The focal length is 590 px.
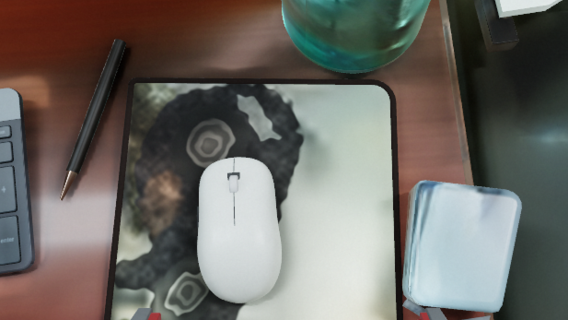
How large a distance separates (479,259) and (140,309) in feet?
0.838

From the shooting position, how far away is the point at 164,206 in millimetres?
433

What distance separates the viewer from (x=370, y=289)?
1.353 ft

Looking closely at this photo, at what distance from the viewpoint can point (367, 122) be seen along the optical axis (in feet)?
1.465

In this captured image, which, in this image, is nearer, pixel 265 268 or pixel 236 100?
pixel 265 268

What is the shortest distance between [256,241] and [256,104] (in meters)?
0.115

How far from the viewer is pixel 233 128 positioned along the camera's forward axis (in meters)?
0.448

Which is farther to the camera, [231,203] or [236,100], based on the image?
[236,100]

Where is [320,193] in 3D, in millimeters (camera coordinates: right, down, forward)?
(27, 25, 432)

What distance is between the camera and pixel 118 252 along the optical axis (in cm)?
42.5

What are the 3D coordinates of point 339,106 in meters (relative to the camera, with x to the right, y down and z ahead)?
(0.043, -0.041, 0.451)

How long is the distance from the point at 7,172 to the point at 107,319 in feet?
0.424

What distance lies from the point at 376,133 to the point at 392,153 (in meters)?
0.020

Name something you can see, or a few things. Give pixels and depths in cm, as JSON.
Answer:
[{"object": "black pen", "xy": [100, 100], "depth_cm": 44.9}, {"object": "white computer mouse", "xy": [233, 223], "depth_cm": 39.4}]

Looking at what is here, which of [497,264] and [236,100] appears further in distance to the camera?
[236,100]

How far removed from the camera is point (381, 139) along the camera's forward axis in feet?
1.451

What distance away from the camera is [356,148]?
17.37 inches

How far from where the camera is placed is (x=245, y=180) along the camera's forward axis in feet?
1.348
